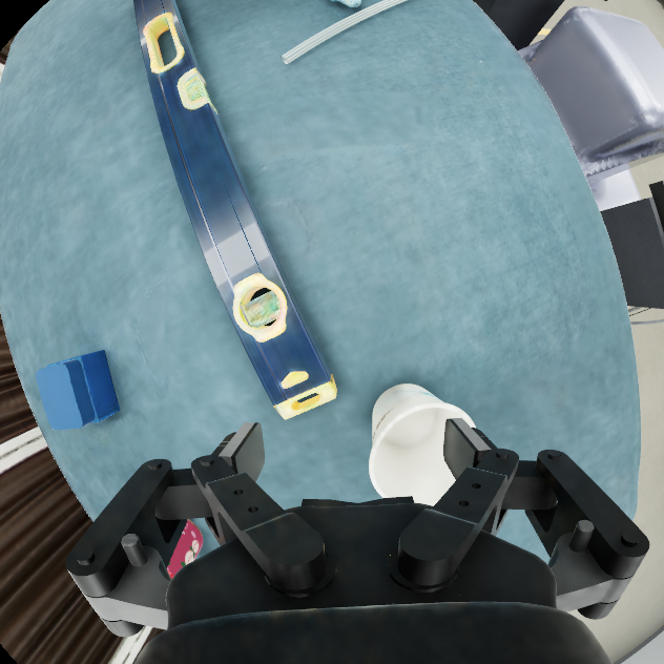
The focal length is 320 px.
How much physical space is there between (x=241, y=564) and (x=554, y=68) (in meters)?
0.600

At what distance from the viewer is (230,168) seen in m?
0.217

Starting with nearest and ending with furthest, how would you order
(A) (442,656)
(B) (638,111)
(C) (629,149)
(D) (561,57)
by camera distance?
(A) (442,656) → (B) (638,111) → (D) (561,57) → (C) (629,149)

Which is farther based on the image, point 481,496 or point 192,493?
point 192,493

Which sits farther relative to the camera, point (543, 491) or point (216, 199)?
point (216, 199)

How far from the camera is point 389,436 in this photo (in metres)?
0.251

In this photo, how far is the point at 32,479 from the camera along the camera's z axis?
41.2cm

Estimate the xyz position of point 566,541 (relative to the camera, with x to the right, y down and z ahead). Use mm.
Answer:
(59, 53, 53)

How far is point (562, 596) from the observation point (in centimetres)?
3.8

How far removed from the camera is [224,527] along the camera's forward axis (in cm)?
7.5

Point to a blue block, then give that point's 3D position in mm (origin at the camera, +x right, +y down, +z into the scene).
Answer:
[81, 384], at (-224, 42, 223)

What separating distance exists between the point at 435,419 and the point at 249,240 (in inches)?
7.94

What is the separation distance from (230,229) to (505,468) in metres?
0.223

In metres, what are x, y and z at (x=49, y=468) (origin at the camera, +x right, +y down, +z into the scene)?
(-0.634, 0.283, 0.473)

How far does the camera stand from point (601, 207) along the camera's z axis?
21.20 inches

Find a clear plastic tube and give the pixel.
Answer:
(337, 25)

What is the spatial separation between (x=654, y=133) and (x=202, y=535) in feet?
2.409

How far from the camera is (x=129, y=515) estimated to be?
0.211 feet

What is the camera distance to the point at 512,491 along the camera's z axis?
87 mm
